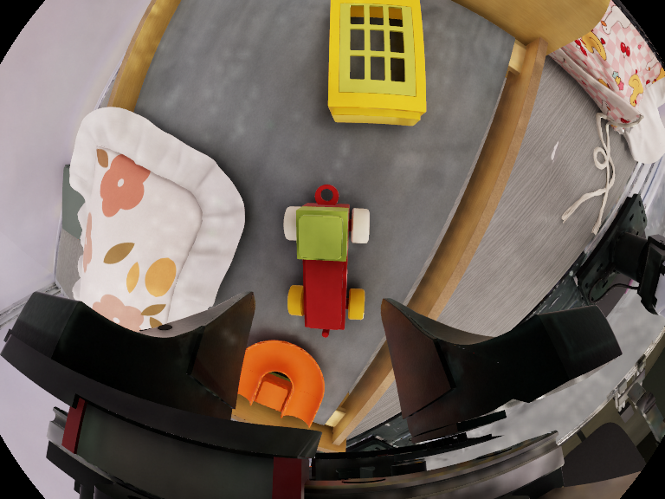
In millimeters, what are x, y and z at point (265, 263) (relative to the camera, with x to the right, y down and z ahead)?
(-60, 13, 229)

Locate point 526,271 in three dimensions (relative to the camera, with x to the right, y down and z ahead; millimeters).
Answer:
(257, 29, 280)

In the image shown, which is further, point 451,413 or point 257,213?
point 257,213

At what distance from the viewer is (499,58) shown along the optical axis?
5.85 inches

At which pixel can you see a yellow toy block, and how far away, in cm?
(370, 109), 15.1 cm

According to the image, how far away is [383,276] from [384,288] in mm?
12

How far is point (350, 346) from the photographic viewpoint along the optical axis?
0.796 feet

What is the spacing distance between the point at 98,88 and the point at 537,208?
687 millimetres

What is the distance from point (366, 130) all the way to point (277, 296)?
16.4 cm

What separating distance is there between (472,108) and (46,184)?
65.0 cm

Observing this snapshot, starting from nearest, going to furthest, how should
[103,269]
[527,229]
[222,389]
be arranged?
1. [222,389]
2. [103,269]
3. [527,229]

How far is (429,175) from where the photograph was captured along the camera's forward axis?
19.3 centimetres

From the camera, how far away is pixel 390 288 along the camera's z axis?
22.3 centimetres

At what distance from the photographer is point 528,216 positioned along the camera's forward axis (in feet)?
0.85

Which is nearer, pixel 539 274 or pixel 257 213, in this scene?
pixel 257 213

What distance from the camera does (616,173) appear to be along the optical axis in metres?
0.22

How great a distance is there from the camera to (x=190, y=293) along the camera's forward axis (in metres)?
0.22

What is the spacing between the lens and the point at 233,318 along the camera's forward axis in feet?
0.35
